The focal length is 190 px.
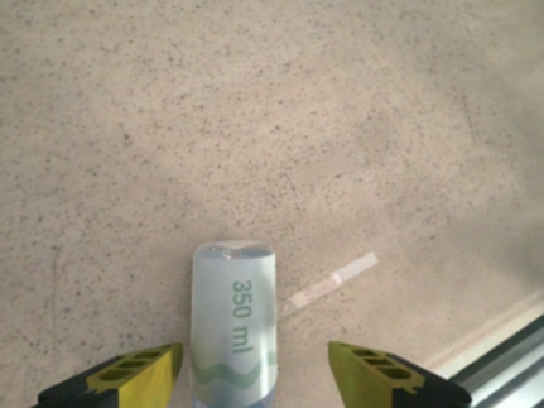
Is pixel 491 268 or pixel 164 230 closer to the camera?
pixel 164 230

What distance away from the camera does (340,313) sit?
6.93 inches

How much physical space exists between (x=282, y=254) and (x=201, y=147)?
0.122 metres

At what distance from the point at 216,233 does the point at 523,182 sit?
32.5 cm

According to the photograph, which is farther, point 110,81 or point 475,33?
point 475,33

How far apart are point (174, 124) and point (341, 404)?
285mm

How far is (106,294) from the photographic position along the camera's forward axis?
14.1cm

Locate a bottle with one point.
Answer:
(237,389)

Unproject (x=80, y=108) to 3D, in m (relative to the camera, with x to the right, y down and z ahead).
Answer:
(-0.171, -0.084, 0.155)

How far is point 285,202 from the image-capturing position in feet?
0.589

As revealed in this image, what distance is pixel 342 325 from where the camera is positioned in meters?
0.175

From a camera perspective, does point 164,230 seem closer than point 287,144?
Yes

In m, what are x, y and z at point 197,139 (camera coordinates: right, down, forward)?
(-0.071, -0.059, 0.171)

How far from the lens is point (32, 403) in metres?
0.123

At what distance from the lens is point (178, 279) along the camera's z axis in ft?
0.503

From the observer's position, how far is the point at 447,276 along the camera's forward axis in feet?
0.659

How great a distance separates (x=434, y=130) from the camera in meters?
0.220

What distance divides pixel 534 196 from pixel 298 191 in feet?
0.844
